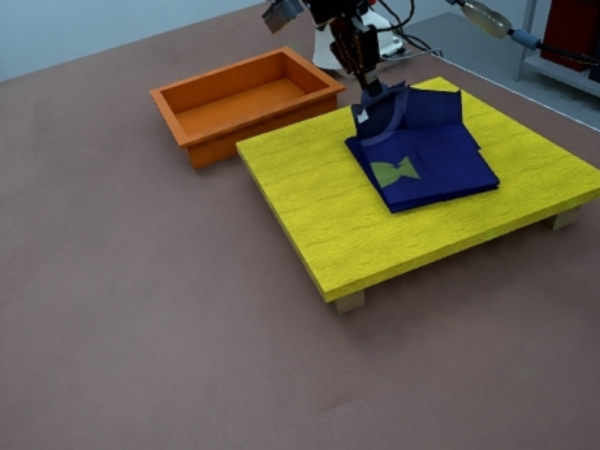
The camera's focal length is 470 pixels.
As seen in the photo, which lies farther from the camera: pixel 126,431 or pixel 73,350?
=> Pixel 73,350
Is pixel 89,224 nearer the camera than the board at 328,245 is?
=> Nope
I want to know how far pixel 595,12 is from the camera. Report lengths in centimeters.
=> 207.9 cm
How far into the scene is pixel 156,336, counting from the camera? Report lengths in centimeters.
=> 63.4 cm
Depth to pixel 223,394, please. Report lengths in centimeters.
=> 55.8 cm
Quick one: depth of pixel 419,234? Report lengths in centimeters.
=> 60.9 cm
